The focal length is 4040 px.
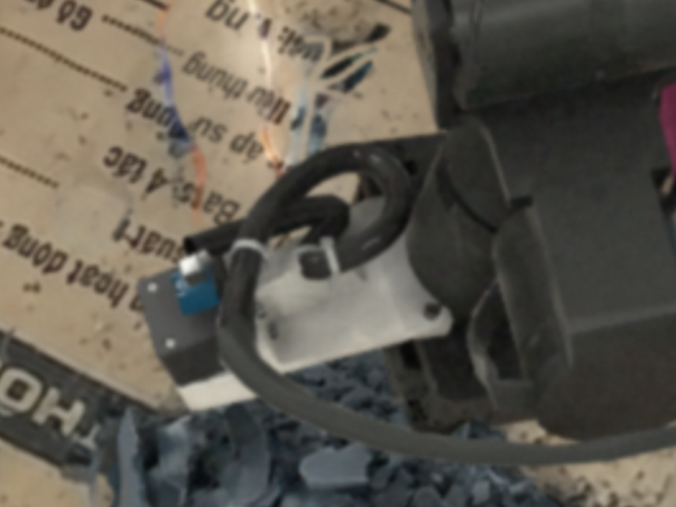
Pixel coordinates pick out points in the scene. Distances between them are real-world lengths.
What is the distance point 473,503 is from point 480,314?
0.690 feet

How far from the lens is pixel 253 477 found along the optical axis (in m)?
1.44

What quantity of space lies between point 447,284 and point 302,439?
17.2 centimetres

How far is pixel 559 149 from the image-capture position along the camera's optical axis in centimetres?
119.0

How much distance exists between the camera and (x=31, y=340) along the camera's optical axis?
1487 millimetres

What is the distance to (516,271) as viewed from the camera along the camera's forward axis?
1.20m

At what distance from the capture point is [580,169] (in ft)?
3.89

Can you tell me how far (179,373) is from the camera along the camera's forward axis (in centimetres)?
128.7

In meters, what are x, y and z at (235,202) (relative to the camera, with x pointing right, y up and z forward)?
(-0.038, 0.019, 1.511)

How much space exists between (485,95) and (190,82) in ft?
1.25

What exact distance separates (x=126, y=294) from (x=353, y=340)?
0.22 meters

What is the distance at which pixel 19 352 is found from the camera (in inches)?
58.46

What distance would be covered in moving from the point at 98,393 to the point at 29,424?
0.090ft

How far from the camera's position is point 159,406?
58.02 inches

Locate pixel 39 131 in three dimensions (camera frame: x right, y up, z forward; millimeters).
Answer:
(-113, 46, 1527)

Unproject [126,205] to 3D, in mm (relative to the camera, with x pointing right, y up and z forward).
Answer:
(-79, 18, 1511)

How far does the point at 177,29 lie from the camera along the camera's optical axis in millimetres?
1545
